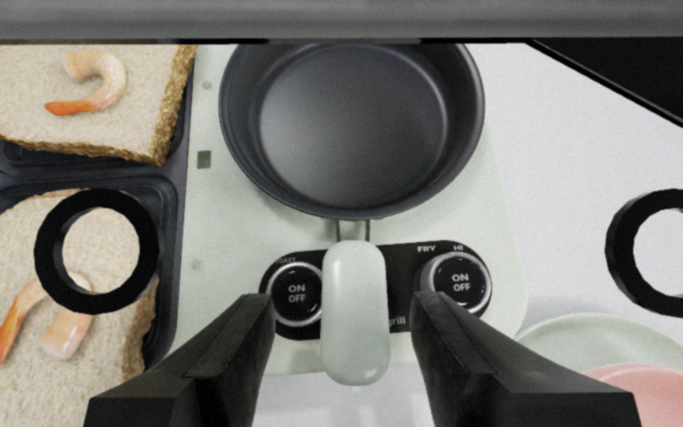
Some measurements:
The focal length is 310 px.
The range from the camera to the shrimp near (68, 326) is 14.6 cm.
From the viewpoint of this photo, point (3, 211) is 19.5 cm away.
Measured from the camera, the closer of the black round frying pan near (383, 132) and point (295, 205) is point (295, 205).
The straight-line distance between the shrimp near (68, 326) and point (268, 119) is 16.1 cm.
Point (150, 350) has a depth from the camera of 16.9 cm.
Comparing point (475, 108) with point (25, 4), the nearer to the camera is point (25, 4).
